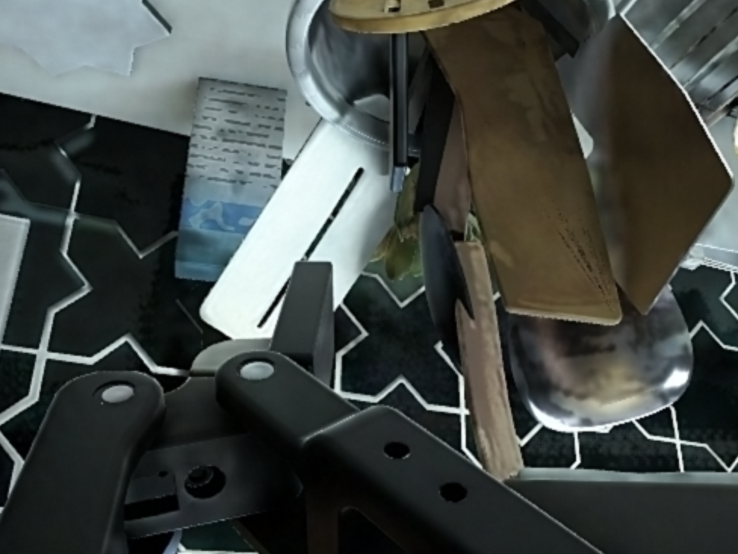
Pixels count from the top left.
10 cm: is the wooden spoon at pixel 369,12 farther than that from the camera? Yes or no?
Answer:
yes
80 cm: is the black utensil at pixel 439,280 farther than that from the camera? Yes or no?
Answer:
no
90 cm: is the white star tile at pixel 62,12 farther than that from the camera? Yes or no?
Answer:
no
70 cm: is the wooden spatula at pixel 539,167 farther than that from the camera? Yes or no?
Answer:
no
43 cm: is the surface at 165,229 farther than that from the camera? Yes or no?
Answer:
yes
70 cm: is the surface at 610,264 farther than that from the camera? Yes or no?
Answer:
no
